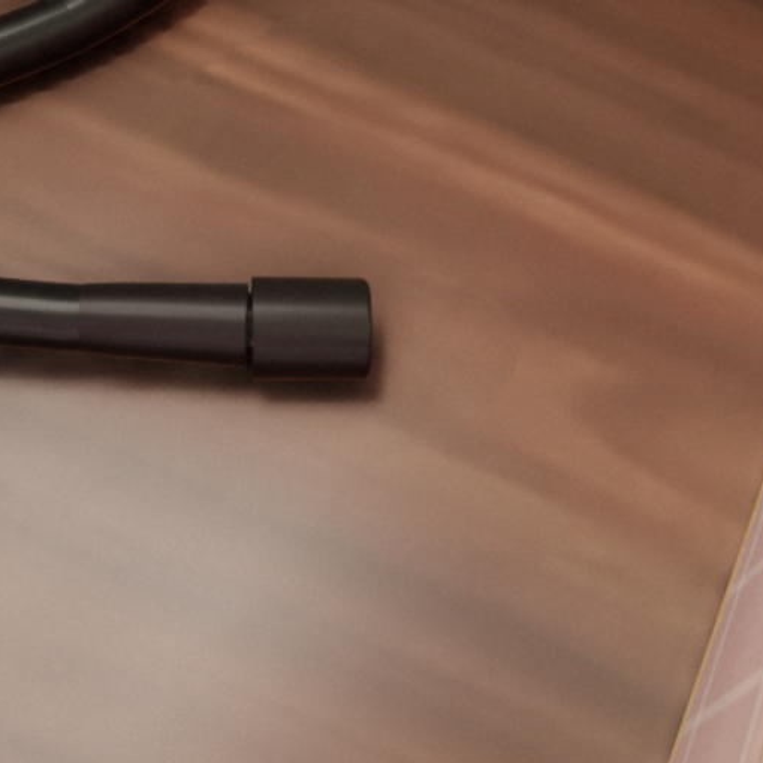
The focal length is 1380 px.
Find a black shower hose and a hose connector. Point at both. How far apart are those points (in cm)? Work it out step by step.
Black shower hose: at (162, 323), depth ≈ 28.5 cm
Hose connector: at (320, 308), depth ≈ 29.0 cm
Gap in the image plane ≈ 3.2 cm
Depth gap = 29.0 - 28.5 = 0.5 cm
Total distance = √(gap in the image plane² + depth gap²) = √(3.2² + 0.5²) = 3.2 cm
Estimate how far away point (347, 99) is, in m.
0.338
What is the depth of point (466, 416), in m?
0.312
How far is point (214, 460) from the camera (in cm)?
29.7
